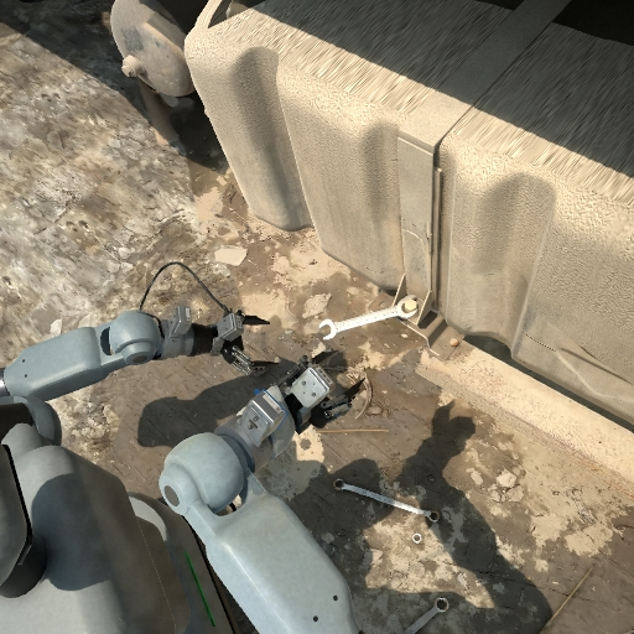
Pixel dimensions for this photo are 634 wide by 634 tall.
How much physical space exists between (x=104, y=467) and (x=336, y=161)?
3.938ft

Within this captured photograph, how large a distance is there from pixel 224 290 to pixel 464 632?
1.112m

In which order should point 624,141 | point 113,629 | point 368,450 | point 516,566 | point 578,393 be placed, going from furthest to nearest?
point 368,450
point 516,566
point 578,393
point 113,629
point 624,141

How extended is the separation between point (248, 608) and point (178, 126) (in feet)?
6.269

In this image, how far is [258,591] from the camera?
0.648 meters

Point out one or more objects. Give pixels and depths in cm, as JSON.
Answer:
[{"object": "silver open end wrench", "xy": [388, 313], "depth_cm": 99.0}, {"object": "silver ring wrench", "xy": [363, 492], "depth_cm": 149.3}]

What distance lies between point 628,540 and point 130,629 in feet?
3.719

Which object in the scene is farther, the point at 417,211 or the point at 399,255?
the point at 399,255

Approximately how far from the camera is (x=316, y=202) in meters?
0.944

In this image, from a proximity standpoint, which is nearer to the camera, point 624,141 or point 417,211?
point 624,141

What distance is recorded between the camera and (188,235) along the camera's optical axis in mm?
1981

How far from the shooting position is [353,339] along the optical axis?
171.3 cm

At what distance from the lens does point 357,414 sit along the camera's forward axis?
5.277 ft

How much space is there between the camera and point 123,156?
2.202 meters

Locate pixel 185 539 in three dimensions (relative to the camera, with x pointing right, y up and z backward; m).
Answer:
(-0.289, -0.487, -1.334)

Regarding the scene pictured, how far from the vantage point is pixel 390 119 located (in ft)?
2.318

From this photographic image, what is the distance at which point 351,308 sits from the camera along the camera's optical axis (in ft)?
5.780

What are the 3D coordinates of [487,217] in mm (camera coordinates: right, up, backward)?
(196, 115, -703)
